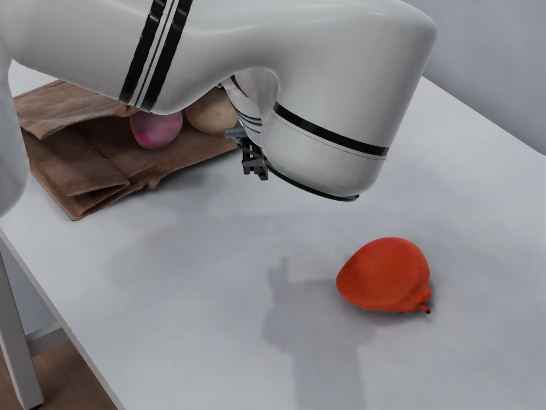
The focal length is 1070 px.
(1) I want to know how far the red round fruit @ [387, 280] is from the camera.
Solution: approximately 104.4 centimeters
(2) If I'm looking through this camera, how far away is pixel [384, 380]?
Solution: approximately 100.0 centimeters
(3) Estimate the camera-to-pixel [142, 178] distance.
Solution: approximately 126.4 centimeters
